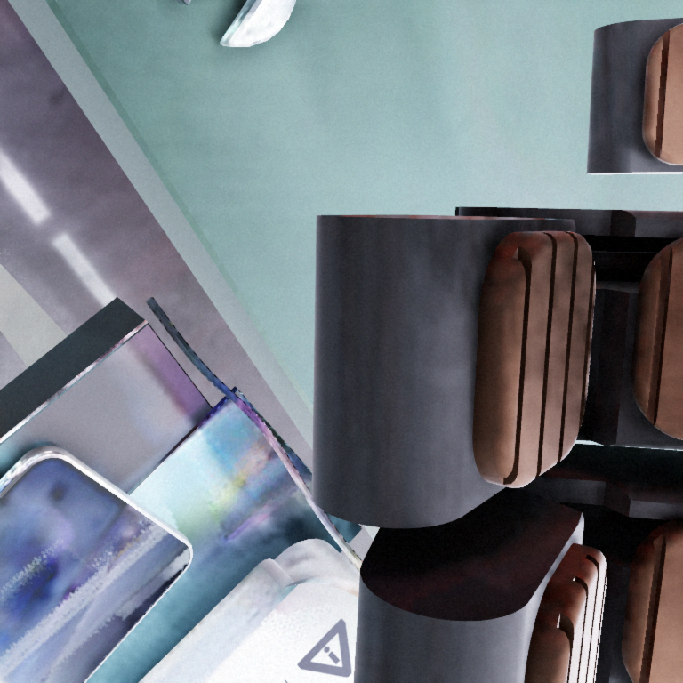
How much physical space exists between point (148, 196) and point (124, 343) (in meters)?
0.089

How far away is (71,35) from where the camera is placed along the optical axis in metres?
0.109

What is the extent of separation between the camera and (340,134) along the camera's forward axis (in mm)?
143

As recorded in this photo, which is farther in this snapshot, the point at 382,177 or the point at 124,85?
the point at 382,177

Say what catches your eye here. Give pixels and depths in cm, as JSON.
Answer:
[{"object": "thin strip", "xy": [294, 472], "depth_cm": 25.3}]

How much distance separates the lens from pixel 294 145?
5.41 inches

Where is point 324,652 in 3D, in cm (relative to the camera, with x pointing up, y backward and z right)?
(-9.4, -22.9, -0.5)

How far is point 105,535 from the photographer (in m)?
0.229

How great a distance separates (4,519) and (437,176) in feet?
0.492

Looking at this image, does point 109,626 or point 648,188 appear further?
point 109,626

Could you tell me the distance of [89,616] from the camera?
0.235m

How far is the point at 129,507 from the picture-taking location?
0.230 metres

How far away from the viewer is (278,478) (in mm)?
275

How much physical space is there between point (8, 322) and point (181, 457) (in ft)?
1.069

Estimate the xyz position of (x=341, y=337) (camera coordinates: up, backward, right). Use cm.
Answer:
(0.0, -4.7, 0.0)

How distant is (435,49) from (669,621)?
11.8 cm

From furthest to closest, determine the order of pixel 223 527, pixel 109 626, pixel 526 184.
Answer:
pixel 223 527 → pixel 109 626 → pixel 526 184

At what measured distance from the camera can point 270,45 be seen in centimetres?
12.8
